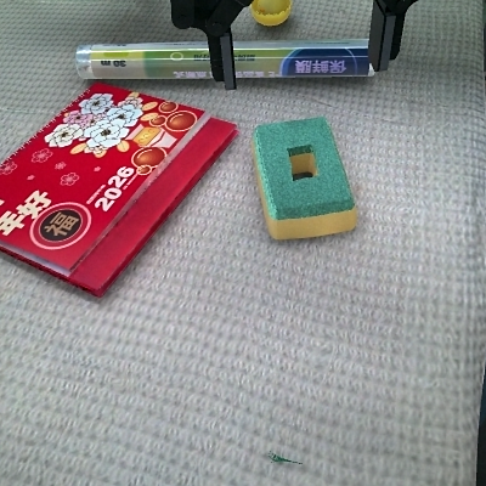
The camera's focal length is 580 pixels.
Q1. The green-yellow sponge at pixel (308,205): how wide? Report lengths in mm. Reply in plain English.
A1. 69 mm or so.

